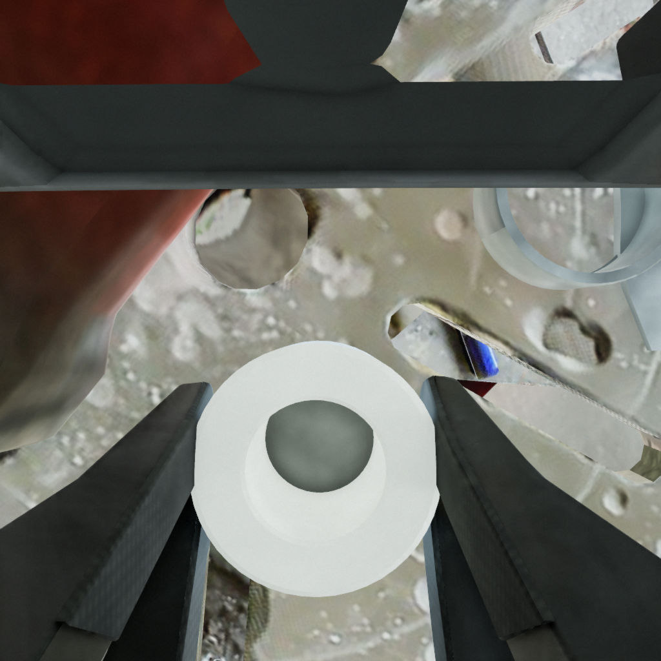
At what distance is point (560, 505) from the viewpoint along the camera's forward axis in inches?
2.96

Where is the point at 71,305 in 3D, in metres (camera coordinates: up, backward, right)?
(0.005, -0.132, -0.046)

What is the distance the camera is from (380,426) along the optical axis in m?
0.100

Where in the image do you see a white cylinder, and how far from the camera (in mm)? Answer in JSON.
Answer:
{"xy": [291, 512], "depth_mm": 113}

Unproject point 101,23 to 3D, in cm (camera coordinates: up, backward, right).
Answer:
(5.0, -12.0, -3.7)

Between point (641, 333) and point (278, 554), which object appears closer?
point (278, 554)

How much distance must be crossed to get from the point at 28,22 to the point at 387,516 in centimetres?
9.6

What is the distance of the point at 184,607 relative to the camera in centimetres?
9.9

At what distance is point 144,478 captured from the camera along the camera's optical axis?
0.081 m

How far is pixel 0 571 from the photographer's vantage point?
0.064 meters

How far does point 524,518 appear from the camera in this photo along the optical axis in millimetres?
73

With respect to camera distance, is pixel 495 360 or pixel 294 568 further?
pixel 495 360

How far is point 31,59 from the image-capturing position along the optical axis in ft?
0.394

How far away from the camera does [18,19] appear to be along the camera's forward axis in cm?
12.0

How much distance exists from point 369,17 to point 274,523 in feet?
0.286

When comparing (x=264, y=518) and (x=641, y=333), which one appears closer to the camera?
(x=264, y=518)

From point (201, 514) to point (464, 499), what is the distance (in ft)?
0.123

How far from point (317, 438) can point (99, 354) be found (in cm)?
5.8
